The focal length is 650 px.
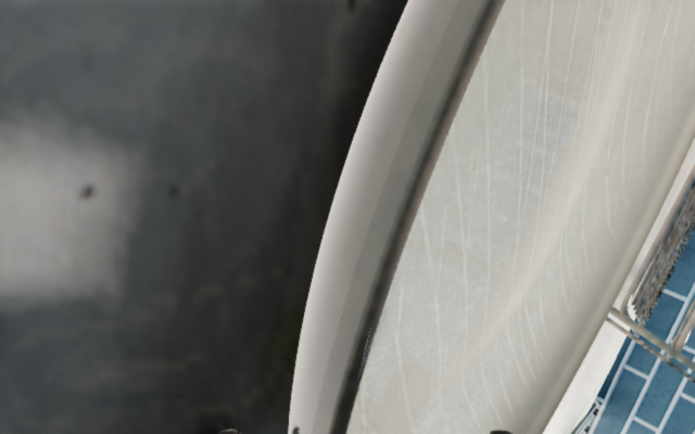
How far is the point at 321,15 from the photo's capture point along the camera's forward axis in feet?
0.250

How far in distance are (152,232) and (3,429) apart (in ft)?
0.076

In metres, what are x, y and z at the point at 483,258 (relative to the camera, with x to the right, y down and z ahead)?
(0.030, 0.009, 0.143)

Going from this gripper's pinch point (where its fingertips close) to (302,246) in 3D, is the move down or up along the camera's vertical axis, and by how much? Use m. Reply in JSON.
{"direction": "up", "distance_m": 0.033}

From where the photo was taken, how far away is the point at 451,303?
137mm

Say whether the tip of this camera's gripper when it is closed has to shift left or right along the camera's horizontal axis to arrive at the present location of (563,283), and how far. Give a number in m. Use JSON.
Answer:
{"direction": "right", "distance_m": 0.069}

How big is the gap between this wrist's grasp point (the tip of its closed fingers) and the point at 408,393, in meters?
0.042

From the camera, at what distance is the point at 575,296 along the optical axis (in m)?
0.221

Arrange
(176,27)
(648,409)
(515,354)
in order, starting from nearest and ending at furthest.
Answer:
(176,27), (515,354), (648,409)

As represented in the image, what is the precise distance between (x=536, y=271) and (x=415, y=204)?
154 millimetres

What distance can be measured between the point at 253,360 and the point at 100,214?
41 mm

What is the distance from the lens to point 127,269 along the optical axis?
67mm

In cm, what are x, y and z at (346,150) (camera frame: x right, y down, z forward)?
(0.0, -1.0, 9.3)

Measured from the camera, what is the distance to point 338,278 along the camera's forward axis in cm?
6.0

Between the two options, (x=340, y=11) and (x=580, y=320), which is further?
(x=580, y=320)

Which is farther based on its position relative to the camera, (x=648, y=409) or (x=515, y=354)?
(x=648, y=409)

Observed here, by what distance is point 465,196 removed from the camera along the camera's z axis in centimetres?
11.7

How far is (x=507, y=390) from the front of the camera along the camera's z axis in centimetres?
20.1

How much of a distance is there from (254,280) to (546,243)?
0.412 feet

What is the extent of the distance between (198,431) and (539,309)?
14.3 centimetres

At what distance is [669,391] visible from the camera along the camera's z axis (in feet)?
3.035

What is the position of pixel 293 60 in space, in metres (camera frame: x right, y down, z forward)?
(-0.006, -0.018, 0.075)

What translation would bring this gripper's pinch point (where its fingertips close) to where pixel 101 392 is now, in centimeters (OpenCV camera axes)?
(-3.0, -1.8, -2.7)

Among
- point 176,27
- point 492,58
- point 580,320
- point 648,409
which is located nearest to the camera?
point 176,27

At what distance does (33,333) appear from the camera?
6.0 cm

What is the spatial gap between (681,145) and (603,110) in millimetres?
59

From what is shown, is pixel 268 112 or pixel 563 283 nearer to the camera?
pixel 268 112
